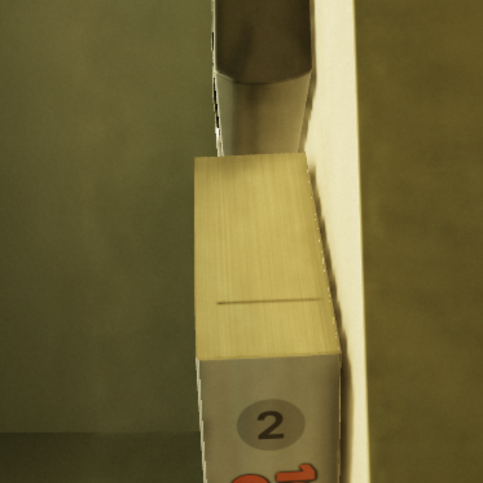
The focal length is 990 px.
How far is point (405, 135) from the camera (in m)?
0.173
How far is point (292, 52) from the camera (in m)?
0.264
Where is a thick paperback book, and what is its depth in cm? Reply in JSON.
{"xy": [268, 298], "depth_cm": 21.4}
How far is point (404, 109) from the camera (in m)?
0.173
